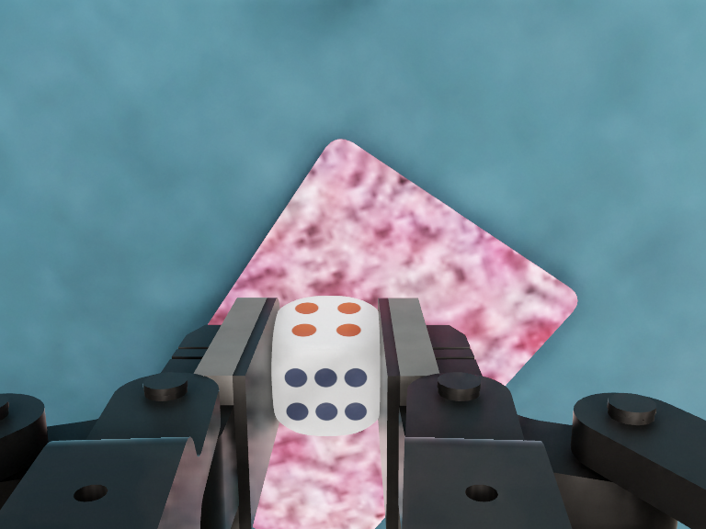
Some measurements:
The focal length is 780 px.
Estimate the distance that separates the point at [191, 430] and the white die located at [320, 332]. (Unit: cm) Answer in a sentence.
The point at [191, 430] and the white die located at [320, 332] sit about 4.5cm from each other.
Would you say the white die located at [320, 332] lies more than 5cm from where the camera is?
Yes
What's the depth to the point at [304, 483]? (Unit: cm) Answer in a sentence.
Along the camera's viewing axis, the point at [304, 483] is 16.6cm out.
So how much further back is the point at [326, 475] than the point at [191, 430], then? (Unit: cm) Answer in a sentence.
Relative to the camera, the point at [326, 475] is deeper than the point at [191, 430] by 8.4cm.
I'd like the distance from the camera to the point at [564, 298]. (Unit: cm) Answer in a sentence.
The point at [564, 298] appears at a camera distance of 14.5cm.
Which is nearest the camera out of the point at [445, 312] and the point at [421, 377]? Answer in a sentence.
Of the point at [445, 312] and the point at [421, 377], the lower depth value goes to the point at [421, 377].
